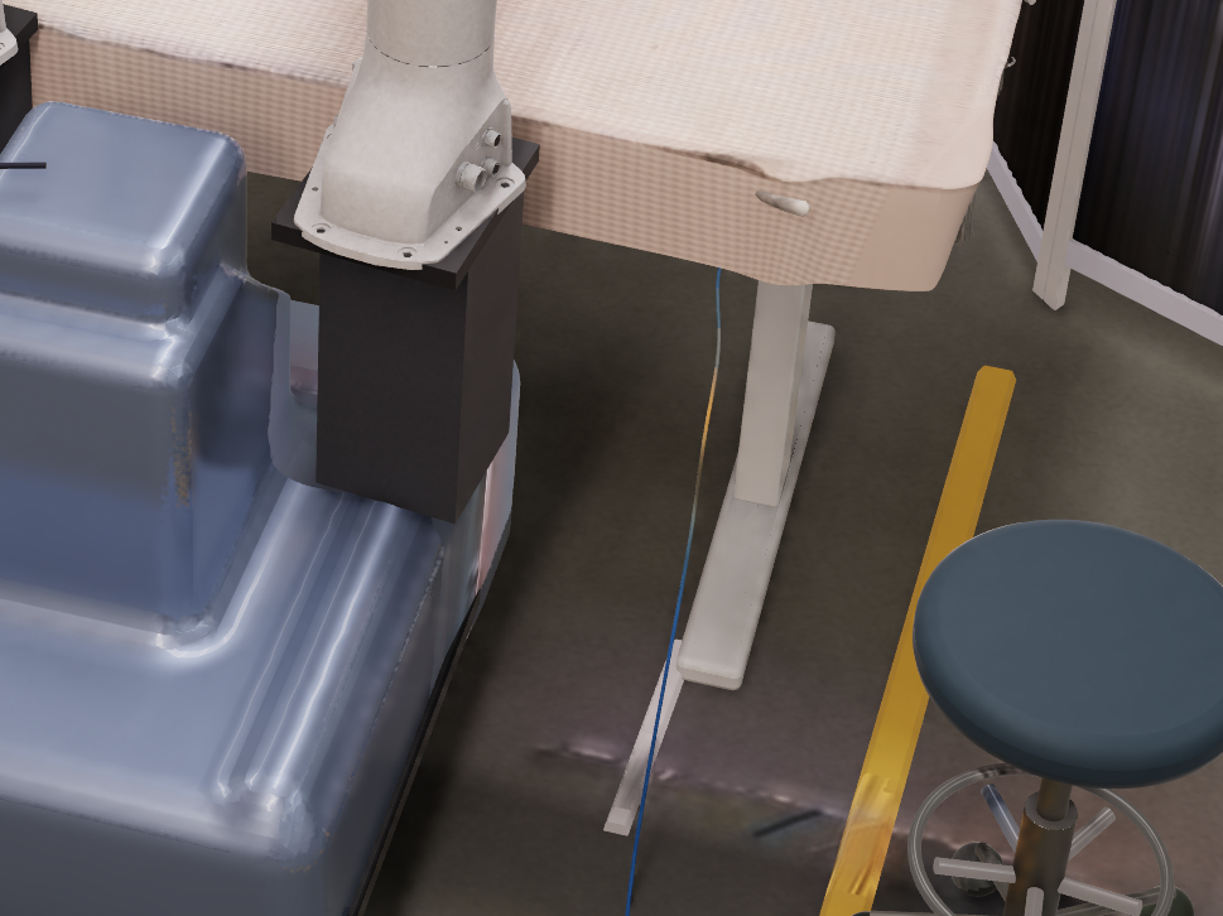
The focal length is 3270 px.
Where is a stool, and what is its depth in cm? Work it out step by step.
Position in the image: (1072, 626)
Edges: (941, 713), (1213, 761)
Apparent size = sqrt((1213 - 941)**2 + (761 - 713)**2) = 276 px
Real size ~ 22.8 cm
Depth = focal length * real size / apparent size = 3270 * 22.8 / 276 = 270.1 cm
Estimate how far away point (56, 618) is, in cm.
291.1
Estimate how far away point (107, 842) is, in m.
2.775
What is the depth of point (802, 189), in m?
2.913
